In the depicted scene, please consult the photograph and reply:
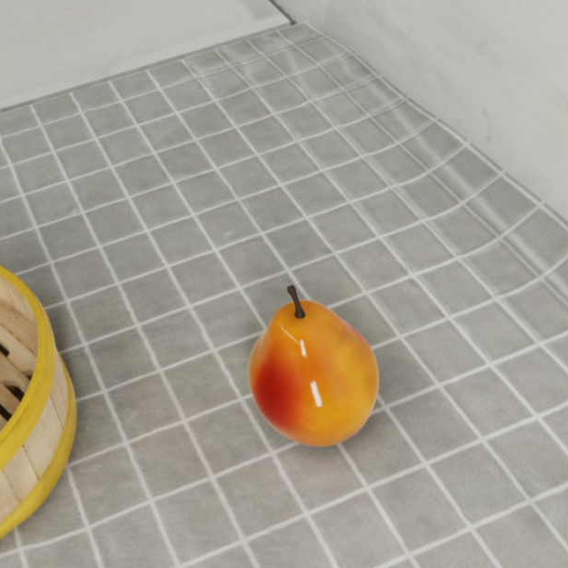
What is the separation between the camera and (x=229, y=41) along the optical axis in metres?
0.908

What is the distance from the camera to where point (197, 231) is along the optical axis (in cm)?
68.4

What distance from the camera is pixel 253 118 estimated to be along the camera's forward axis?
0.791 metres

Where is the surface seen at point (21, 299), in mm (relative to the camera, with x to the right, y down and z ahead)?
(-170, 10, 569)

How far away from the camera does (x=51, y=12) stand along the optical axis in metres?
0.979

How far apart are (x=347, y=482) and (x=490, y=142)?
0.308 metres

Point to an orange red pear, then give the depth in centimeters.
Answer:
(307, 390), 48.8 centimeters

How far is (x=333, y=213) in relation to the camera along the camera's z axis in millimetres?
687

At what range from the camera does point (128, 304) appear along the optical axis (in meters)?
0.629

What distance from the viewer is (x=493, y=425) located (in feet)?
1.744

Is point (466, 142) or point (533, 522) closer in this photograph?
point (533, 522)

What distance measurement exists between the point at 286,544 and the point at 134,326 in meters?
0.204

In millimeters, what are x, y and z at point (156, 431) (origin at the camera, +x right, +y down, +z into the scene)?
(-80, 92, 544)

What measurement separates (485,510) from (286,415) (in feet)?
0.402

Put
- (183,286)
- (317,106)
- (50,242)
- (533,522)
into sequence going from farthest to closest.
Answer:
1. (317,106)
2. (50,242)
3. (183,286)
4. (533,522)

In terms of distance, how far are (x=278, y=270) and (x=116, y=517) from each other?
225mm

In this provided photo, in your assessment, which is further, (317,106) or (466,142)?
(317,106)

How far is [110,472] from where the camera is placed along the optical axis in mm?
523
